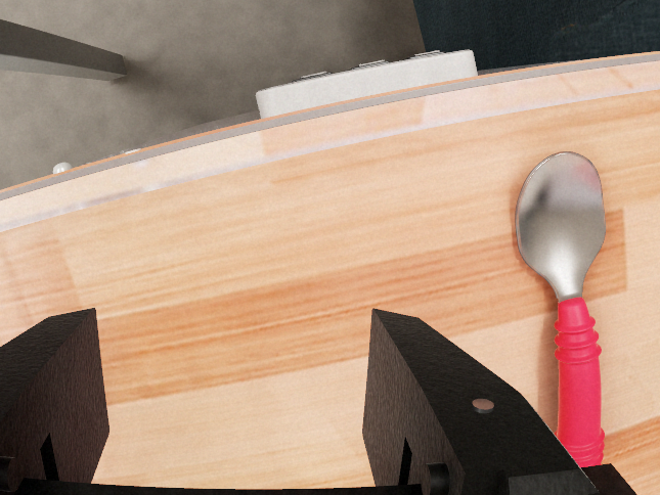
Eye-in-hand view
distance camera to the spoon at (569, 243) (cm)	19.8
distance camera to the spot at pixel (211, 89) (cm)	101.9
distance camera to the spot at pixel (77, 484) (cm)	5.9
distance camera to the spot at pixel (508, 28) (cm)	66.0
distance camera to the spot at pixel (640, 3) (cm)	39.8
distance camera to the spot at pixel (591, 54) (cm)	49.7
